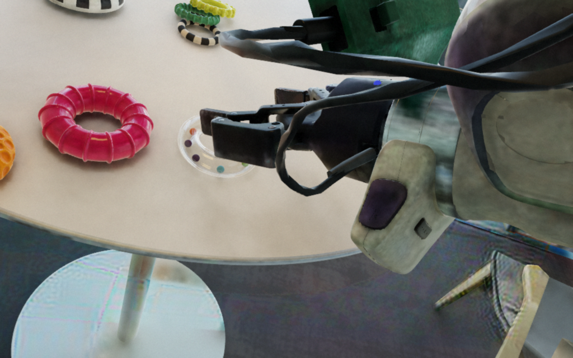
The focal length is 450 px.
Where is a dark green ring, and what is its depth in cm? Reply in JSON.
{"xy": [212, 19], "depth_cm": 62.3}
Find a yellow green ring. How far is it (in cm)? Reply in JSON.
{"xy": [221, 10], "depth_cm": 63.9}
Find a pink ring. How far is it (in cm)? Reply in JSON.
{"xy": [137, 116], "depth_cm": 41.8}
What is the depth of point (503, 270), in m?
1.586
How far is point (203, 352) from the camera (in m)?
1.388
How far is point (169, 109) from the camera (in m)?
0.484
